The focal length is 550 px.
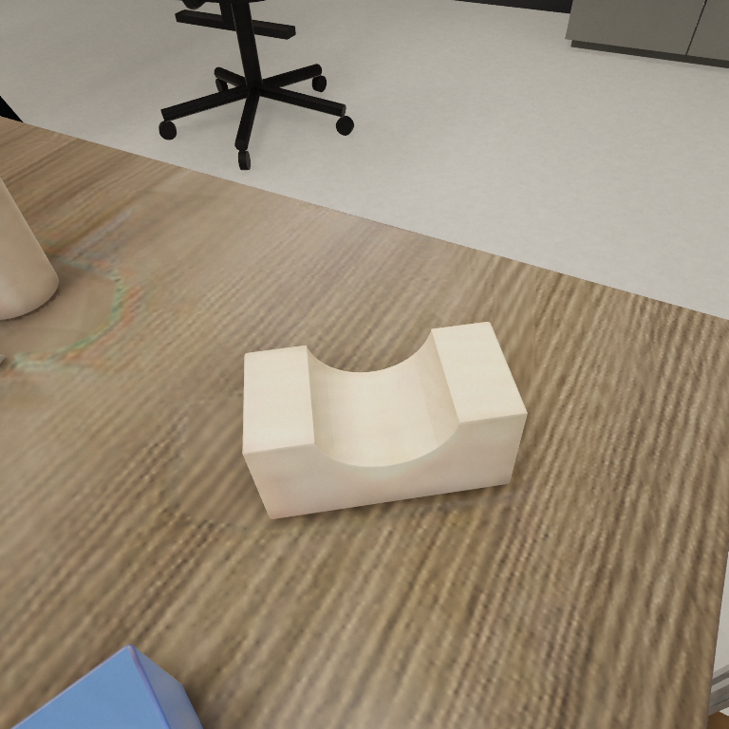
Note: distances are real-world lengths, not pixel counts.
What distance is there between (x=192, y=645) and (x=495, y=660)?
6.4 cm

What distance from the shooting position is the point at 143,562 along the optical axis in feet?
0.425

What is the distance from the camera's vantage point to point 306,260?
0.204m

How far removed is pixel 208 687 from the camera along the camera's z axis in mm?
112

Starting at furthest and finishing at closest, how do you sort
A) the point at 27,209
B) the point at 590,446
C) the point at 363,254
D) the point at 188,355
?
the point at 27,209
the point at 363,254
the point at 188,355
the point at 590,446

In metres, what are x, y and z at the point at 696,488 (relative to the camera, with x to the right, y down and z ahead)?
(0.083, 0.031, 0.137)

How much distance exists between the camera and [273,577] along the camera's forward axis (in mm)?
126

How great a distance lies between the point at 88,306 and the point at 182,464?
80 millimetres

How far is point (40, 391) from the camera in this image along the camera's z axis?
16.6 centimetres

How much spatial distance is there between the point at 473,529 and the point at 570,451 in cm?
3.5

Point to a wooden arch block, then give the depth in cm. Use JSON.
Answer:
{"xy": [327, 439], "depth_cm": 12.1}

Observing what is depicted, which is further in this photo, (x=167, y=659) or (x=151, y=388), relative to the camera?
(x=151, y=388)

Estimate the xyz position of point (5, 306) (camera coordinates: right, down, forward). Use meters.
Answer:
(-0.120, -0.020, 0.184)

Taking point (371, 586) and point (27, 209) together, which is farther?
point (27, 209)

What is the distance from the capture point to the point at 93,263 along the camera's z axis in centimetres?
20.8

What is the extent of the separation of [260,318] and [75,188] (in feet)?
0.423

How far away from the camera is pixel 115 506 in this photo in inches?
5.49

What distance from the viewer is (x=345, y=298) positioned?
18.9 centimetres
